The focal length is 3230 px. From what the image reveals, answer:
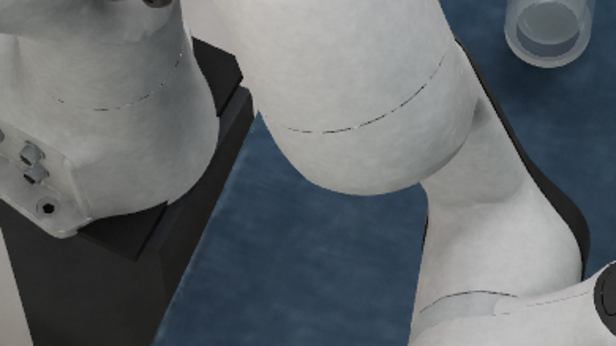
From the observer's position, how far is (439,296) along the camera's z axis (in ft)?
6.13

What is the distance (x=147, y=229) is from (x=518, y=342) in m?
0.49

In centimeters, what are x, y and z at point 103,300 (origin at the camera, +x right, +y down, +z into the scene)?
(-15.2, 9.5, 241.4)

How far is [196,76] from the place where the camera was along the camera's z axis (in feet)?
7.39

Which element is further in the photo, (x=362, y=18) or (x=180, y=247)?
(x=180, y=247)

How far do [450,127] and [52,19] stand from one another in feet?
1.25

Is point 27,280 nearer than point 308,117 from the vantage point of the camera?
No

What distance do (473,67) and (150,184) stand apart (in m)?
0.48

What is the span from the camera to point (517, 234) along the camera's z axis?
6.184 ft

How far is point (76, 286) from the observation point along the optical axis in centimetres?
241.6

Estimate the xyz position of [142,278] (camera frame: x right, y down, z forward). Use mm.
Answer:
(-119, 76, 2329)

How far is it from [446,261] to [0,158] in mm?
498

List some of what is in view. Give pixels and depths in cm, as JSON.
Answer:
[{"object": "clear jar", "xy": [534, 21], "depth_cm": 225.1}]

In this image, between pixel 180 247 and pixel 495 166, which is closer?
pixel 495 166

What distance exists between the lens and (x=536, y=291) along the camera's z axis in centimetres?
186.3

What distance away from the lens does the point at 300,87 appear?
1.65 metres

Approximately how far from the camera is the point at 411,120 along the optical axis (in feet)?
5.50

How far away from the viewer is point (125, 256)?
225.8 cm
